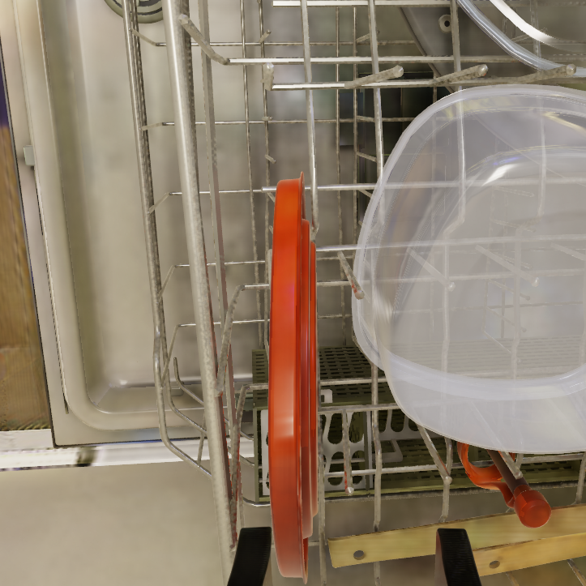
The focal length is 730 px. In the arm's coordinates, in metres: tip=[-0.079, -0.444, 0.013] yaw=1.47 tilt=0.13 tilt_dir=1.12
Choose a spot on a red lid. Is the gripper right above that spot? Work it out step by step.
Red lid: at (285, 305)
Where the gripper would land: (316, 400)
Error right in the image ~ -0.011 m
Error up in the image ~ 0.040 m
Image right, in the arm's axes = (cos(yaw), sin(yaw)) = (cos(1.47), sin(1.47)) = (0.101, 0.995)
Image up, in the arm's axes = (-sin(yaw), cos(yaw)) = (-0.995, 0.101)
Move = error right * image right + error up * image up = -0.011 * (0.101, 0.995) + 0.040 * (-0.995, 0.101) = (-0.041, -0.007) m
Goal = tip + move = (-0.079, -0.444) + (-0.041, -0.007) = (-0.120, -0.451) m
Length of the move = sqrt((-0.041)**2 + (-0.007)**2) = 0.042 m
Lined up (within 0.02 m)? 0.042 >= 0.02, so no
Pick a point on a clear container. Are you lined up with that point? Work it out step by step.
Clear container: at (470, 241)
Where the gripper would land: (316, 400)
Error right in the image ~ 0.065 m
Error up in the image ~ 0.055 m
Image right, in the arm's axes = (cos(yaw), sin(yaw)) = (cos(1.47), sin(1.47)) = (0.101, 0.995)
Image up, in the arm's axes = (-sin(yaw), cos(yaw)) = (-0.995, 0.101)
Move = error right * image right + error up * image up = 0.065 * (0.101, 0.995) + 0.055 * (-0.995, 0.101) = (-0.048, 0.070) m
Goal = tip + move = (-0.079, -0.444) + (-0.048, 0.070) = (-0.127, -0.374) m
Length of the move = sqrt((-0.048)**2 + 0.070**2) = 0.085 m
Lined up (within 0.02 m)? 0.085 >= 0.02, so no
